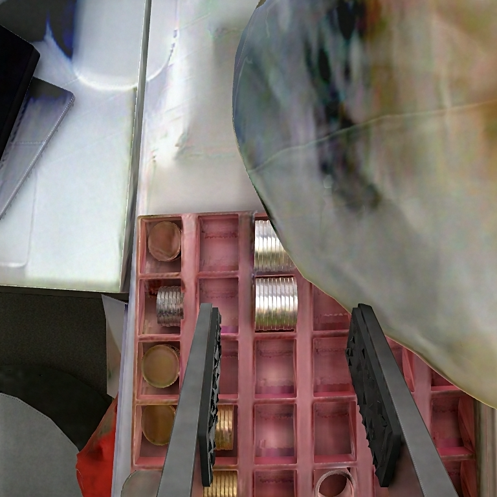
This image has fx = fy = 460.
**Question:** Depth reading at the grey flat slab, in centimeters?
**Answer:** I'd estimate 24.7 centimeters.

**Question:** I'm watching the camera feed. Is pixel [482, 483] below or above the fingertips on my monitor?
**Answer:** In the camera image, pixel [482, 483] is below the fingertips.

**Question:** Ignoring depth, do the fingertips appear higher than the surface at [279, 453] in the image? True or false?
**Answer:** True.

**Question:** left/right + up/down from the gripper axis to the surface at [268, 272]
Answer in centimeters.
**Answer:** You'd move 0.3 centimeters left and 1.0 centimeters down.

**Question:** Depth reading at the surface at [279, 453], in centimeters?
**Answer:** I'd estimate 21.6 centimeters.

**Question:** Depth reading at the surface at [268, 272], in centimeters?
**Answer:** I'd estimate 21.4 centimeters.

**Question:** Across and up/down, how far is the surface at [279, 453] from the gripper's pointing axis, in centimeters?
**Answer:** It's 0.2 centimeters right and 8.5 centimeters down in the gripper's frame.

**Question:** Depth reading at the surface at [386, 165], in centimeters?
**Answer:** I'd estimate 15.2 centimeters.

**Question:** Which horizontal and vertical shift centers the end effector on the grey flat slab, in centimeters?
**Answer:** Slide 12.2 centimeters left and 5.2 centimeters up.

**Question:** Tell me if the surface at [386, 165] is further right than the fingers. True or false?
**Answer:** true

